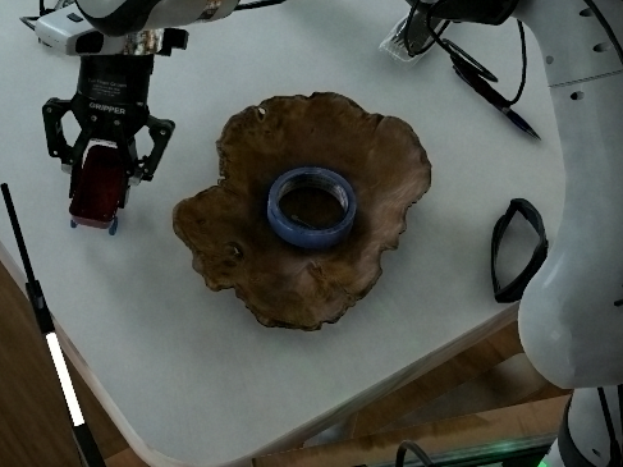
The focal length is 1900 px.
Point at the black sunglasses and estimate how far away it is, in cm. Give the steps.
Position in the image: (513, 296)
Opposite edges: (491, 250), (547, 250)
Apparent span = 547 - 491 = 56 px
True span ≈ 6.3 cm
Depth = focal length · true span / apparent span = 1900 · 6.3 / 56 = 213.8 cm
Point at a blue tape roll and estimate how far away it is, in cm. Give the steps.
Position in the image: (312, 236)
Opposite edges: (267, 207), (355, 207)
Apparent span = 355 - 267 = 88 px
True span ≈ 9.6 cm
Depth = focal length · true span / apparent span = 1900 · 9.6 / 88 = 207.3 cm
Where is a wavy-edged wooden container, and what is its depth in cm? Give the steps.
Position in the image: (232, 210)
Opposite edges: (216, 150), (382, 253)
Apparent span = √((382 - 216)² + (253 - 150)²) = 195 px
True span ≈ 21.7 cm
Depth = focal length · true span / apparent span = 1900 · 21.7 / 195 = 211.4 cm
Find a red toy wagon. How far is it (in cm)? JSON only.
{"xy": [102, 204], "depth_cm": 204.0}
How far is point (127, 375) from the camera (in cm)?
195.1
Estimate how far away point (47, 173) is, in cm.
210.6
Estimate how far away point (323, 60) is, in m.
2.233
